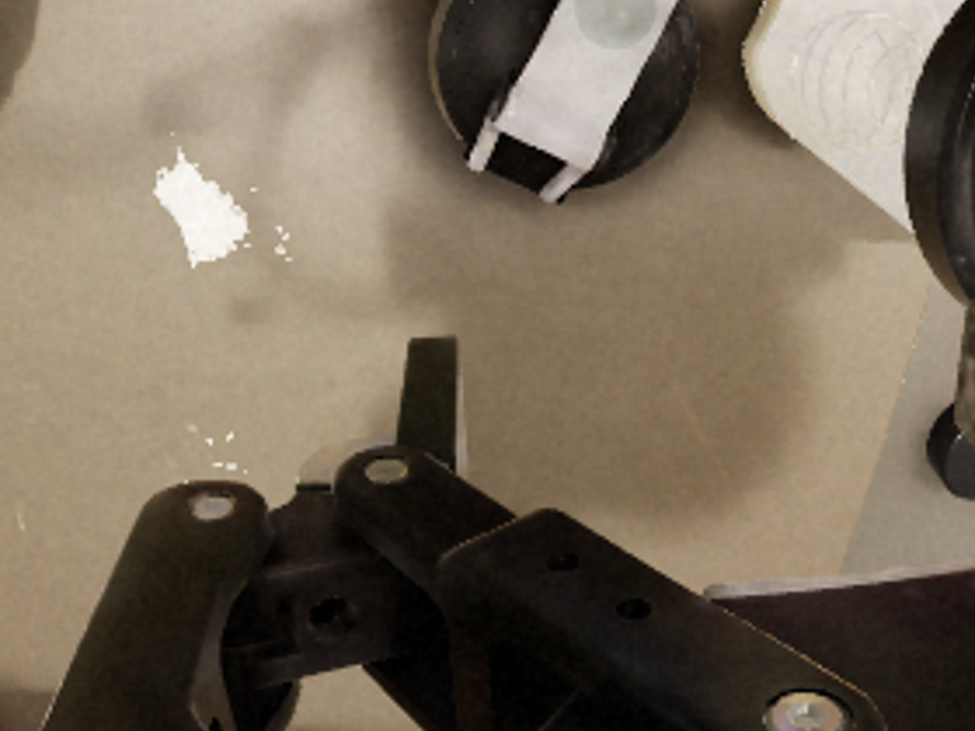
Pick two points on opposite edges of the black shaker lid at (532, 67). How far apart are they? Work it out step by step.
Real size ≈ 9.3 cm
Edges: (439, 107), (685, 4)
Size in pixels = √((685 - 439)² + (107 - 4)²) = 267 px
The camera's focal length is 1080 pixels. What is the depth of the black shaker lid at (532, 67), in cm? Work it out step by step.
Distance = focal length · real size / size in pixels = 1080 · 9.3 / 267 = 37.6 cm
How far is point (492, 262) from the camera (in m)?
0.413
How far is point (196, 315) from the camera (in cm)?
41.2
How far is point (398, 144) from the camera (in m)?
0.397
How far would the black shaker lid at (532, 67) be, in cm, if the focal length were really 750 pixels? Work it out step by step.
Distance = focal length · real size / size in pixels = 750 · 9.3 / 267 = 26.1 cm
